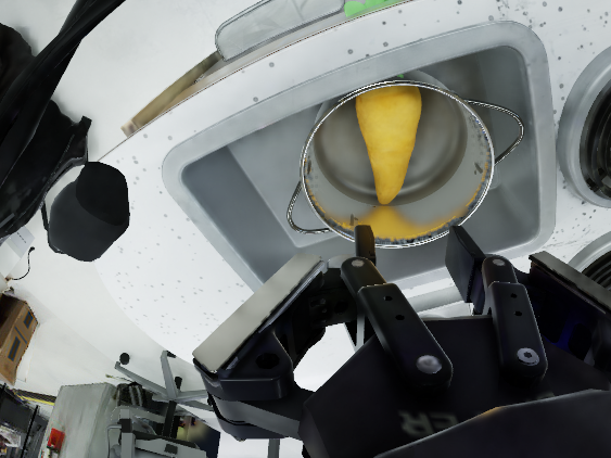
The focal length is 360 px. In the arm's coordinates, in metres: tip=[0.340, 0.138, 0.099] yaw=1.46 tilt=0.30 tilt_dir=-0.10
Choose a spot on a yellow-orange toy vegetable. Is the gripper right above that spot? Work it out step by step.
Yellow-orange toy vegetable: at (397, 107)
Spot straight below the gripper: (388, 149)
Gap right in the image ~ 0.003 m
Gap up in the image ~ 0.034 m
Image right, in the arm's axes = (cos(yaw), sin(yaw)) = (cos(1.46), sin(1.46)) = (0.111, 0.994)
Image up, in the arm's axes = (-sin(yaw), cos(yaw)) = (-0.994, 0.111)
Move = gap right * image right + gap up * image up = 0.003 * (0.111, 0.994) + 0.034 * (-0.994, 0.111) = (-0.033, 0.007) m
Goal = tip + move = (0.340, 0.138) + (-0.033, 0.007) = (0.307, 0.145) m
Length of the move = sqrt((-0.033)**2 + 0.007**2) = 0.034 m
Lined up (within 0.02 m)? 0.034 >= 0.02, so no
